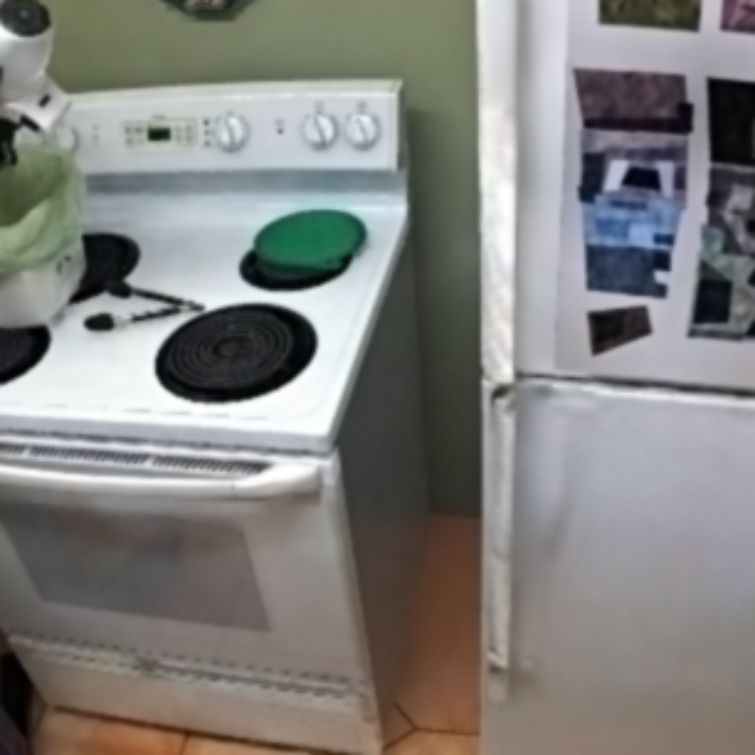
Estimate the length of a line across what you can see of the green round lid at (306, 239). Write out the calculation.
True span ≈ 19.2 cm
Endpoints: (254, 239), (364, 239)
Span in the image = 364 - 254 = 110 px
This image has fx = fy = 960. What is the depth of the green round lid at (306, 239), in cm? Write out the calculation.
Distance from the camera = focal length · true span / span in the image = 960 · 19.2 / 110 = 167.6 cm
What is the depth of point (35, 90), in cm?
109.3
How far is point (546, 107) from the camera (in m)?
0.763
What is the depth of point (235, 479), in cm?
128.9
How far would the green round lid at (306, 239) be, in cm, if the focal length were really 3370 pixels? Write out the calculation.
Distance from the camera = focal length · true span / span in the image = 3370 · 19.2 / 110 = 588.2 cm
